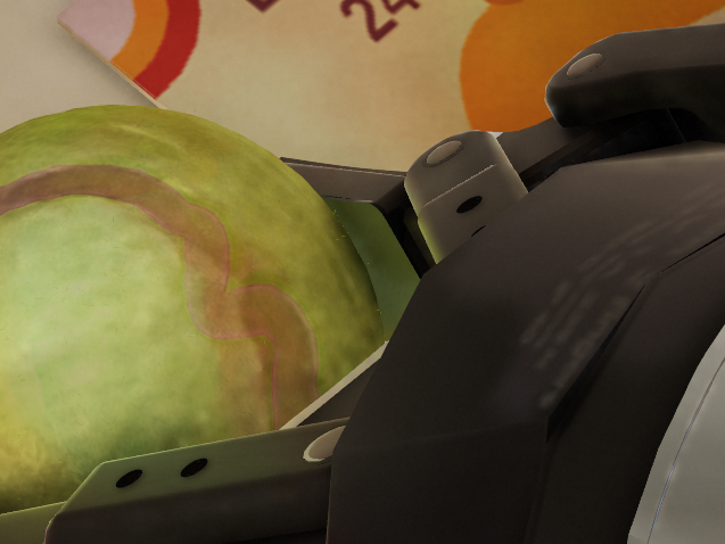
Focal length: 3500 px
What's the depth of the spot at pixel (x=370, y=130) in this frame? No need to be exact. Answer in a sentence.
The z-distance from the camera to the spot at pixel (x=370, y=130) is 52 cm.
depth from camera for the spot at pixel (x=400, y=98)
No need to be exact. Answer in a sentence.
The spot at pixel (x=400, y=98) appears at a camera distance of 52 cm.
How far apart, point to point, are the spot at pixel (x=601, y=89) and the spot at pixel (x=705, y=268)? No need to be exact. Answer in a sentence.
The vector from the spot at pixel (x=601, y=89) to the spot at pixel (x=705, y=268) has a length of 12 cm.
